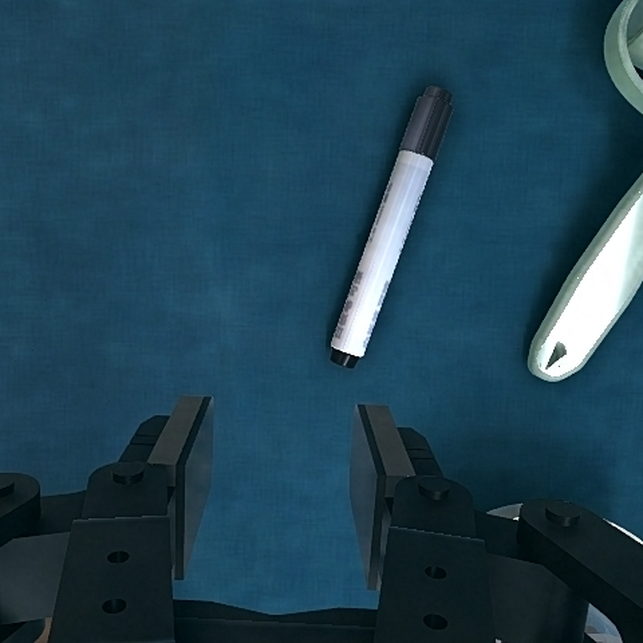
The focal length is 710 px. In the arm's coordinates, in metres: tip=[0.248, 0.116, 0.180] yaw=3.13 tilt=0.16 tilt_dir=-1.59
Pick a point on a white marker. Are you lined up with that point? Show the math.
White marker: at (358, 300)
Spot straight below the gripper: (286, 340)
Offset right in the picture ≈ 0.034 m
Offset up in the picture ≈ 0.022 m
Picture right, in the arm's axes = (cos(yaw), sin(yaw)) = (cos(3.13), sin(3.13)) = (-1.000, 0.012)
Picture up, in the arm's axes = (-sin(yaw), cos(yaw)) = (-0.012, -1.000)
Move = offset right · picture right + offset up · picture up = 0.034 · (-1.000, 0.012) + 0.022 · (-0.012, -1.000) = (-0.034, -0.022) m
New position = tip + move = (0.248, 0.116) + (-0.034, -0.022) = (0.214, 0.094) m
Distance to move = √((-0.034)² + (-0.022)²) = 0.040 m
Lined up (within 0.02 m)? 0.040 ≥ 0.02, so no
